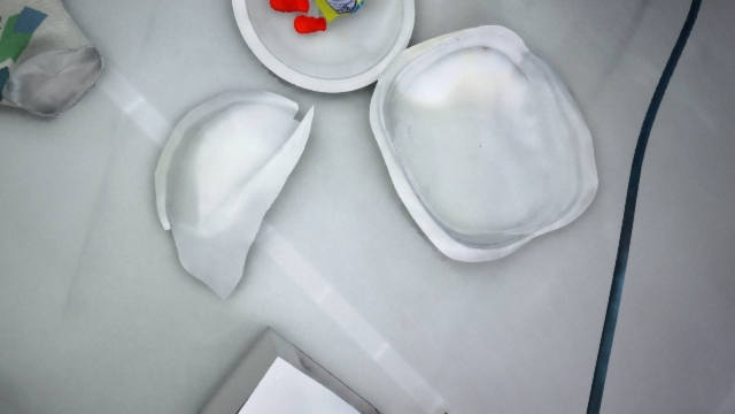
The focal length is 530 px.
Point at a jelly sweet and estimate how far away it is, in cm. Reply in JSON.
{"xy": [303, 22], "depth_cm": 43.2}
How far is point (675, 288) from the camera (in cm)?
52.4
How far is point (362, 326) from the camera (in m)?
0.45
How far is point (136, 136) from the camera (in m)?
0.41
